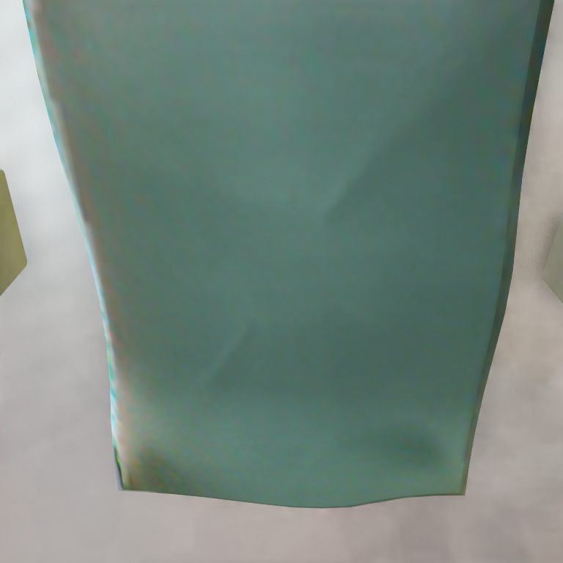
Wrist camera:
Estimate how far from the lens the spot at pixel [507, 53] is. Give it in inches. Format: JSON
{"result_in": 2.2}
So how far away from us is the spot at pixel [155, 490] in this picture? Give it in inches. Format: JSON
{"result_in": 3.6}
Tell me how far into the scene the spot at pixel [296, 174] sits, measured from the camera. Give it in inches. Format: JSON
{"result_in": 2.5}
